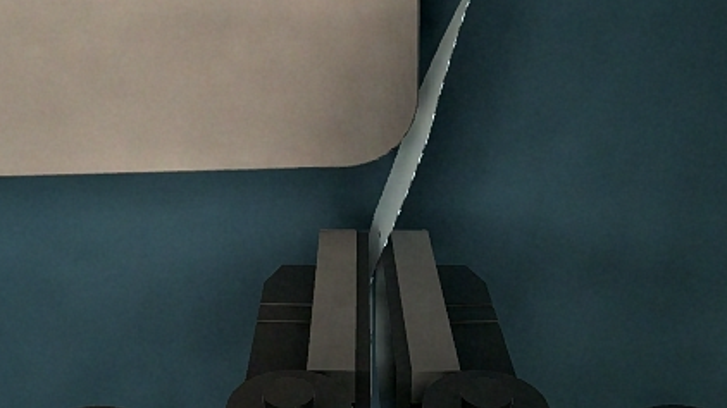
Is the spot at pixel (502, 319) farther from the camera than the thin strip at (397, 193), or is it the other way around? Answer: the spot at pixel (502, 319)
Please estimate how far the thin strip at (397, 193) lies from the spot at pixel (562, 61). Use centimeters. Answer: about 3.1 centimetres
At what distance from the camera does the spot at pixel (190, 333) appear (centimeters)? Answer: about 14.9 centimetres
